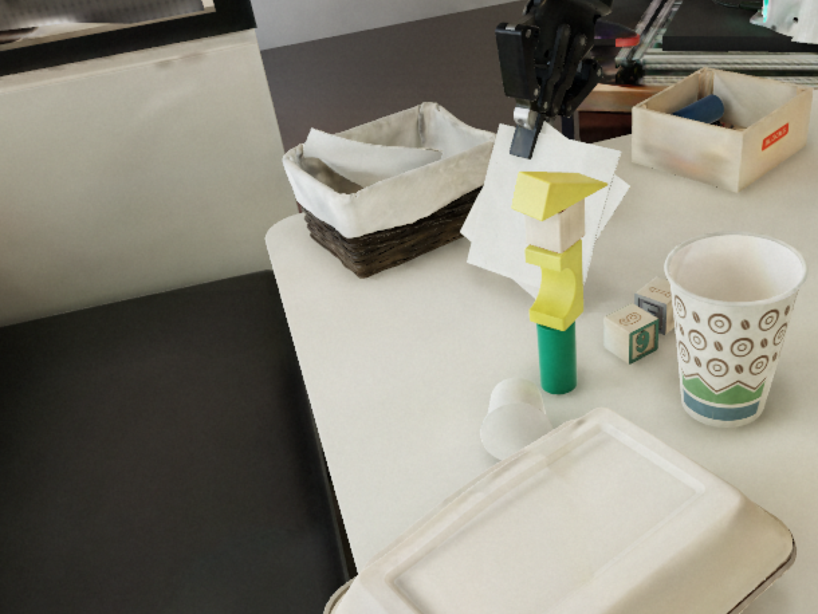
Ranking the yellow block at column 565, row 291 and the wooden box at column 707, row 150 by depth, the farther comes out as the wooden box.
Between the white paper cup at column 723, row 359 and the white takeout box at column 601, row 606, the nearer to the camera turns out to be the white takeout box.
The segment joining the yellow block at column 565, row 291 and the wooden box at column 707, row 150 has a length of 35.0 cm.
A grasp on the white paper cup at column 723, row 359 requires a jaw opening of about 7.5 cm.
